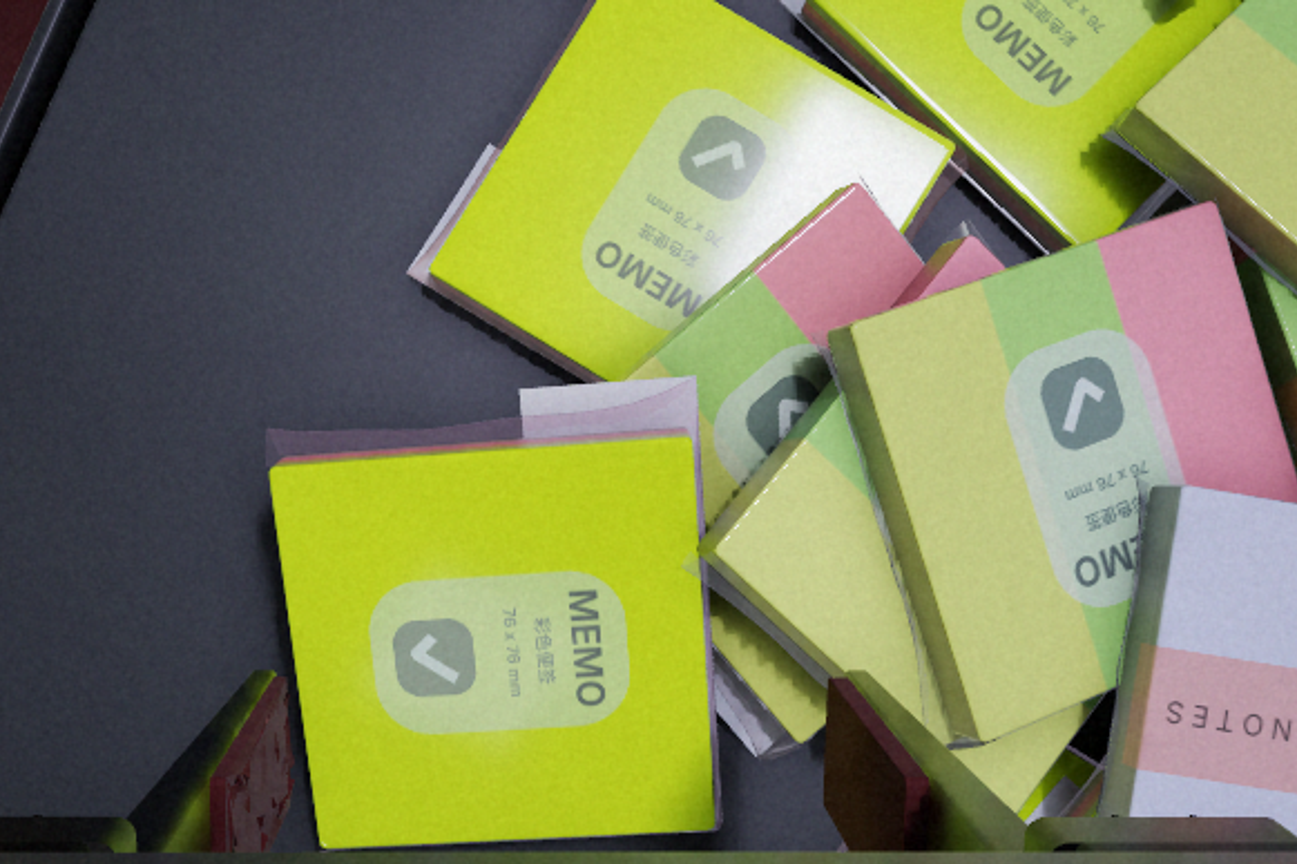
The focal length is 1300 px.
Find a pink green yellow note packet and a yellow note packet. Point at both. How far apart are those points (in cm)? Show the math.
Pink green yellow note packet: pixel (990, 528), depth ≈ 22.7 cm
Yellow note packet: pixel (434, 644), depth ≈ 24.2 cm
Difference across the image ≈ 10.1 cm
Depth difference = 24.2 − 22.7 = 1.5 cm
Straight-line distance = √(difference across the image² + depth difference²) = √(10.1² + 1.5²) = 10.2 cm
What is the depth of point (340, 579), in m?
0.240
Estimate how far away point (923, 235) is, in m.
0.268
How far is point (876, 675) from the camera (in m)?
0.233
